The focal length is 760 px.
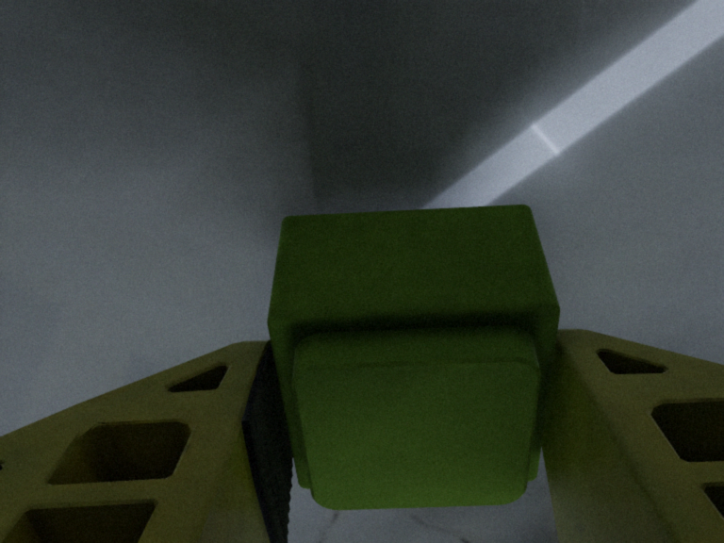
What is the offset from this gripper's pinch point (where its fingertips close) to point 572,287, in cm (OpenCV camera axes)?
(3.1, -0.7, 3.4)

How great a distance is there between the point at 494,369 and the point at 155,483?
0.04 m

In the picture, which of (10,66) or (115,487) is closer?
(115,487)

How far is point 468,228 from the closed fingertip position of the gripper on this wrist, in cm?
1.8

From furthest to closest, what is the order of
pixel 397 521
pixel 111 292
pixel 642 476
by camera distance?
pixel 397 521, pixel 111 292, pixel 642 476

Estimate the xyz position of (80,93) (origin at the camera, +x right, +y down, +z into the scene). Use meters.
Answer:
(-0.041, -0.026, 0.110)

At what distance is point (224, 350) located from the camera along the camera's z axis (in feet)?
0.29

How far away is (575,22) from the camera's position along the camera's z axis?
0.341 feet

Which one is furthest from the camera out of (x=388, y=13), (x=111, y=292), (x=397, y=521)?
(x=397, y=521)

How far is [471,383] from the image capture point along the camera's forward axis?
0.08m

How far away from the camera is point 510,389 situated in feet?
0.27

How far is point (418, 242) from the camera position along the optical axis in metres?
0.09

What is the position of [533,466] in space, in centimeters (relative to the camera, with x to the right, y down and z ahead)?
(2.2, 2.5, 9.8)

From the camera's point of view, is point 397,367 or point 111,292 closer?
point 397,367

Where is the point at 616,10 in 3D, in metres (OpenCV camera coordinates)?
(0.034, -0.035, 0.103)

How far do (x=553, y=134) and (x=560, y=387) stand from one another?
1.80 inches

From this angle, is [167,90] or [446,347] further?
[167,90]

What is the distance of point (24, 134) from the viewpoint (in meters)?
0.11

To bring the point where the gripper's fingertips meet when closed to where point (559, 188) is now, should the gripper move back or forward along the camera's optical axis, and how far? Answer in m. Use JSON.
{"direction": "forward", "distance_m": 0.020}

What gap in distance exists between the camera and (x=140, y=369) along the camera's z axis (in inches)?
5.79

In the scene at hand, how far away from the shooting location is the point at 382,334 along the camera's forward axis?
8.2cm

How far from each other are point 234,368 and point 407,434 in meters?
0.02

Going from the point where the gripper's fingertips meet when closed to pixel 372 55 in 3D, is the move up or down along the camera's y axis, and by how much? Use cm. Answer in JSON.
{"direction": "up", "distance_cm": 4.0}

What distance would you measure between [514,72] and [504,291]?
41mm

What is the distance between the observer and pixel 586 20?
0.10 meters

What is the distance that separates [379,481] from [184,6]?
0.220ft
